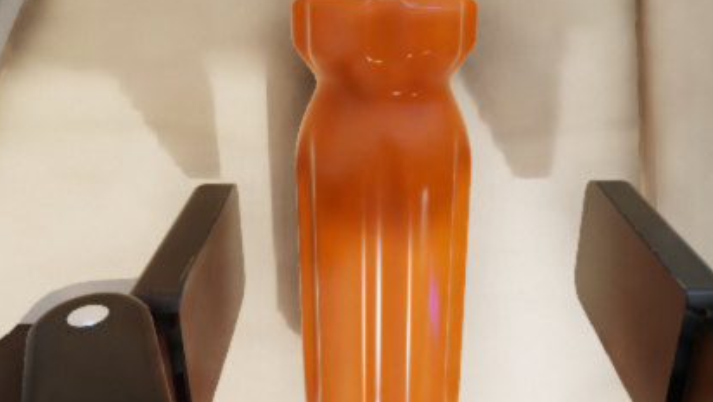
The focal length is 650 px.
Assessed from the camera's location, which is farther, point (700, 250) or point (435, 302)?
point (700, 250)

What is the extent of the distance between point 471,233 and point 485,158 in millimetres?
16

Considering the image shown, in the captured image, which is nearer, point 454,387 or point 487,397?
point 454,387

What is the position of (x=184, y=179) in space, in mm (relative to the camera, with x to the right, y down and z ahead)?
(-34, -4, 130)

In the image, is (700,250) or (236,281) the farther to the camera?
(700,250)

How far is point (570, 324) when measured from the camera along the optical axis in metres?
0.141

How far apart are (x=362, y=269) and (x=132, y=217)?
0.184 ft

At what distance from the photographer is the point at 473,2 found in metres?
0.096

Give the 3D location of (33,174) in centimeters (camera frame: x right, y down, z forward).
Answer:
(-6.4, -0.5, 13.0)

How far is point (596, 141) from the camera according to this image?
0.125 meters

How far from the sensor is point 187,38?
11.9cm

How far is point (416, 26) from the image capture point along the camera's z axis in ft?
0.290

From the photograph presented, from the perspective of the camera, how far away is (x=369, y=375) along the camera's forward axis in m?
0.112

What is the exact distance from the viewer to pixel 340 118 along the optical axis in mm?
98

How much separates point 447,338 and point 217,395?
62 mm

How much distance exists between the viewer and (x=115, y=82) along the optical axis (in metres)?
0.122

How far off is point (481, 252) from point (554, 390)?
0.040m

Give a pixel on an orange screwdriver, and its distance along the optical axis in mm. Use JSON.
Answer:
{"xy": [355, 356], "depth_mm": 110}
